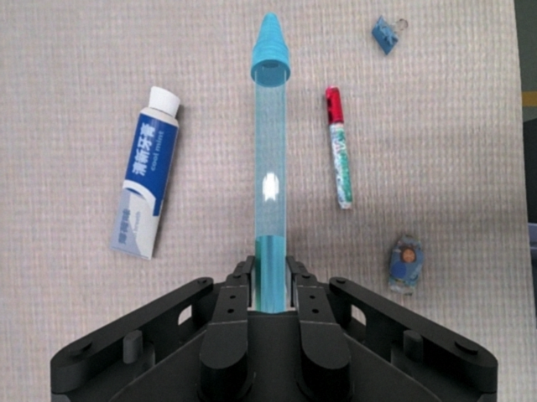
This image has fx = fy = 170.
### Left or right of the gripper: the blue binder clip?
right

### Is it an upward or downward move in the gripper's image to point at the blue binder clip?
up

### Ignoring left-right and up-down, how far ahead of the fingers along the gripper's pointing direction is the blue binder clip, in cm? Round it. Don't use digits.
seven centimetres

